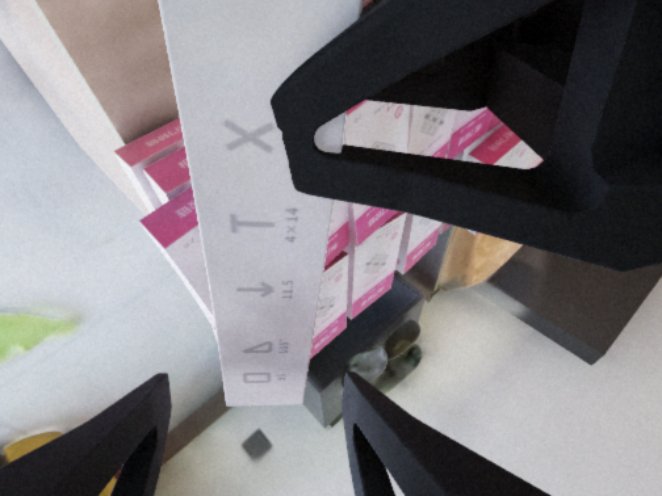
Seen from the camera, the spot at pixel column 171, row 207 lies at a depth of 20 centimetres.
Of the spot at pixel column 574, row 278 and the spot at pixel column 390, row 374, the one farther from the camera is the spot at pixel column 574, row 278.
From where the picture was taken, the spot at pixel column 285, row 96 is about 6 centimetres away.
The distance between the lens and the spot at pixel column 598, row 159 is 7 centimetres.
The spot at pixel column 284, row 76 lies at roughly 6 centimetres from the camera.
